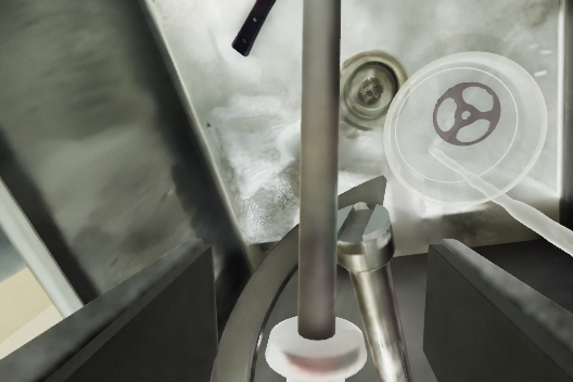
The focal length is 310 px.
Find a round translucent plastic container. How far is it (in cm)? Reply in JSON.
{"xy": [411, 111], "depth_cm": 51.2}
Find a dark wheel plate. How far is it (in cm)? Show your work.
Position in the image: (454, 91)
Edges: (444, 92), (488, 135)
Apparent size = sqrt((488 - 444)^2 + (135 - 92)^2) = 62 px
Physical size ≈ 9.7 cm
Distance = focal length * physical size / apparent size = 310 * 9.7 / 62 = 48.5 cm
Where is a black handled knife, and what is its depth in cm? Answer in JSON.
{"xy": [251, 24], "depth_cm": 47.8}
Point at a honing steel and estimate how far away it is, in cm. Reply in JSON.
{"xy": [323, 369], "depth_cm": 8.2}
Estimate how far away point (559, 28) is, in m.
0.429
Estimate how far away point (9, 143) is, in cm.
29.3
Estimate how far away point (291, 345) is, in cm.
8.8
